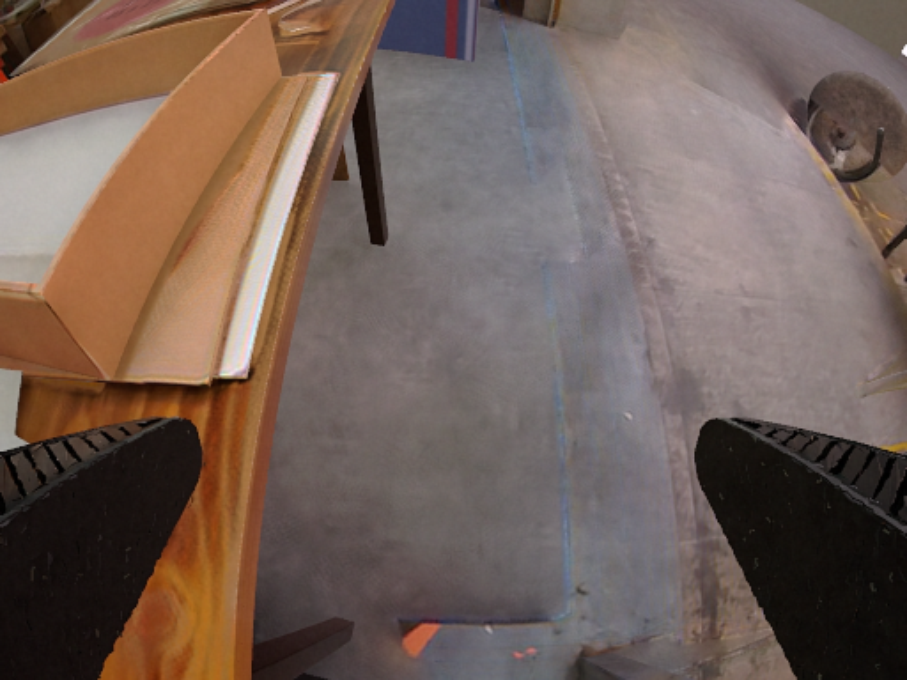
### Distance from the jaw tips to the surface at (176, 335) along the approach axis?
About 10.1 cm

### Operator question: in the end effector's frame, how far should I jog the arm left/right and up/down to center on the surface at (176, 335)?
Left 12.5 cm, down 2.1 cm

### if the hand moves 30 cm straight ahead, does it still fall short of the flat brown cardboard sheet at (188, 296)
No

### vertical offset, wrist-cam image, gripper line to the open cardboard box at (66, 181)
Up 6.9 cm

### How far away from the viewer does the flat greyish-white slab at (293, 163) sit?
About 24.2 cm

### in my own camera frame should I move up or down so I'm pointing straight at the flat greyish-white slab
Up

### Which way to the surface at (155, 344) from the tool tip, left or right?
Left

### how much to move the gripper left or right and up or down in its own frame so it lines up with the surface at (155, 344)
Left 13.6 cm, down 2.4 cm

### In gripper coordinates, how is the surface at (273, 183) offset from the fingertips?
Left 10.2 cm, up 4.2 cm, forward 18.2 cm

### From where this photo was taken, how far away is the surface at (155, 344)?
About 17.6 cm

